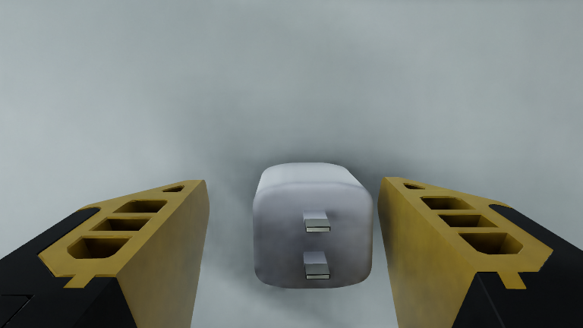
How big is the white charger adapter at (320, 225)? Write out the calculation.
Actual span ≈ 3.5 cm
Edges: (252, 225), (372, 225)
Span in the image = 372 - 252 = 120 px
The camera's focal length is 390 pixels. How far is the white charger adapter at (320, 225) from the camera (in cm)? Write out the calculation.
Depth = focal length * actual span / span in the image = 390 * 3.5 / 120 = 11.4 cm
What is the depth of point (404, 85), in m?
0.151
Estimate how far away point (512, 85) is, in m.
0.152
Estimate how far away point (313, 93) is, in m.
0.151
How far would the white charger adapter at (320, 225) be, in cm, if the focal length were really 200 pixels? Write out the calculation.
Depth = focal length * actual span / span in the image = 200 * 3.5 / 120 = 5.8 cm
